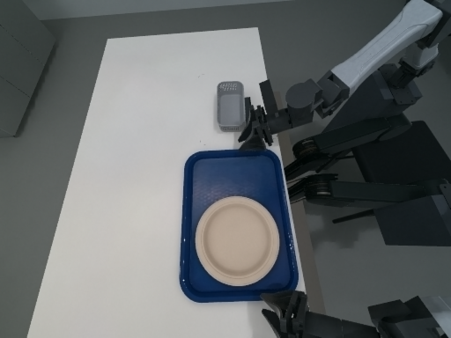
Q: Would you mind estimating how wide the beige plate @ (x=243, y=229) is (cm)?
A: The beige plate @ (x=243, y=229) measures 22.3 cm across.
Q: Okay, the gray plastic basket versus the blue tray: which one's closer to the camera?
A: From the camera's viewpoint, the closer of the gray plastic basket and the blue tray is the blue tray.
